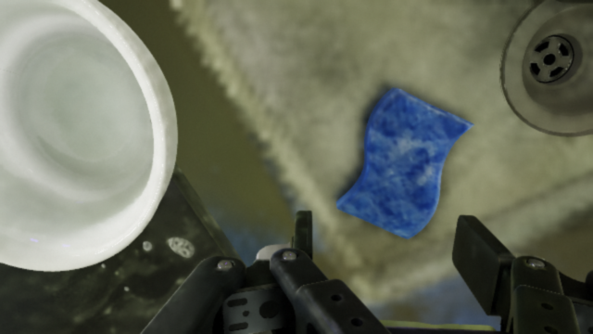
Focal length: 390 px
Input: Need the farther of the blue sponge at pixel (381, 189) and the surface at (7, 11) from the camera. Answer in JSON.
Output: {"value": "blue sponge at pixel (381, 189)"}
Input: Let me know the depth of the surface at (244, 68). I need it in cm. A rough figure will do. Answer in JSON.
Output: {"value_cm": 32}
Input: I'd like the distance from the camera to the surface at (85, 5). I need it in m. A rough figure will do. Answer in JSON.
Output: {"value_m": 0.13}
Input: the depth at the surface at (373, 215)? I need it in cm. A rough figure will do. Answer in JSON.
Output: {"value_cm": 33}
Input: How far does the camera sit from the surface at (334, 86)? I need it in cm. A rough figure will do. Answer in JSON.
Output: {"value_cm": 32}
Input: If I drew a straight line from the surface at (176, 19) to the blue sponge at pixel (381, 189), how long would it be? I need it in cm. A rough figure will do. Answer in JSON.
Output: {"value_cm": 21}
